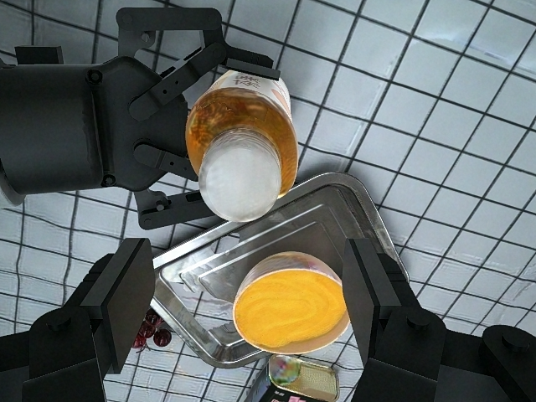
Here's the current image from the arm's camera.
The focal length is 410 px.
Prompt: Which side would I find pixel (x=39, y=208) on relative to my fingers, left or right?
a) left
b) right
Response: a

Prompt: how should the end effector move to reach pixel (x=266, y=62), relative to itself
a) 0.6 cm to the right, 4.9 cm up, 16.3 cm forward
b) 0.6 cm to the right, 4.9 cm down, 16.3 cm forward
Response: a

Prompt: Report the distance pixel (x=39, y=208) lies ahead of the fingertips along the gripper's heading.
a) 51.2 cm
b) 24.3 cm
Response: b

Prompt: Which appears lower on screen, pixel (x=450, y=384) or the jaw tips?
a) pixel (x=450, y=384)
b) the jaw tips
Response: a

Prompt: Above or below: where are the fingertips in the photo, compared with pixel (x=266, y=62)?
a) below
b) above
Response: a

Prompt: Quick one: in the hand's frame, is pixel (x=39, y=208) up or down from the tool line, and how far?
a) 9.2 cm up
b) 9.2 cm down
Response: b

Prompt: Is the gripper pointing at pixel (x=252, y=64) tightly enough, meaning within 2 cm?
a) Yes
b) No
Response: b

